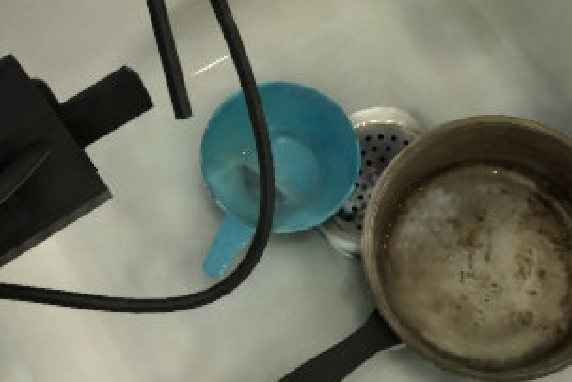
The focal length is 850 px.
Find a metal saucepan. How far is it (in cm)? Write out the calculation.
Pixel: (552, 251)
Edge pixels: (395, 156), (441, 368)
Size in pixels = sqrt((441 - 395)**2 + (368 - 156)**2) = 217 px
Physical size ~ 13.0 cm
Distance from the camera = focal length * physical size / size in pixels = 850 * 13.0 / 217 = 50.9 cm
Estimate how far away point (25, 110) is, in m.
0.193
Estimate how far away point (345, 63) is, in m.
0.587
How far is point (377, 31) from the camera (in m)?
0.594
